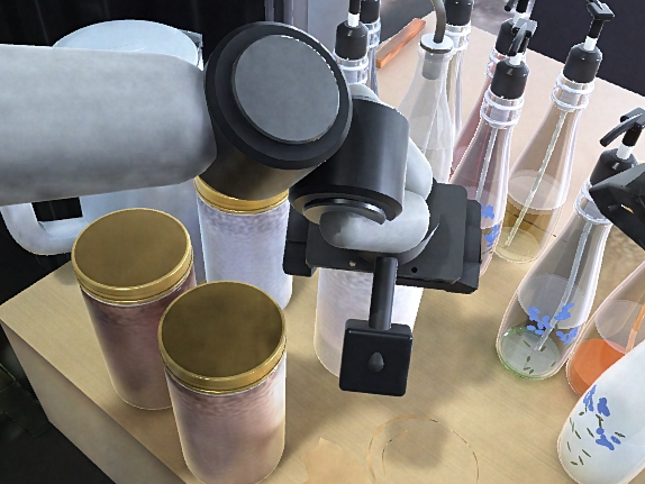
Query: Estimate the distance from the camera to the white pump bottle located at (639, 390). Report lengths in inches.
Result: 18.8 inches
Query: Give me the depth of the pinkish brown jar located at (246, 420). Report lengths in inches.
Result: 18.8 inches
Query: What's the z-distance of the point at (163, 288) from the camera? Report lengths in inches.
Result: 19.7 inches
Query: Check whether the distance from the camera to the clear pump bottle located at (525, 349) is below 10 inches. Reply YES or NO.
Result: NO
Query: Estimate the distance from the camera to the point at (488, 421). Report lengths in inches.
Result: 24.2 inches
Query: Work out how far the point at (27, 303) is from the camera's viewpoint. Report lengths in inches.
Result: 27.0 inches
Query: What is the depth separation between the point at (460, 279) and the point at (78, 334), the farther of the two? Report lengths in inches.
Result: 8.8 inches
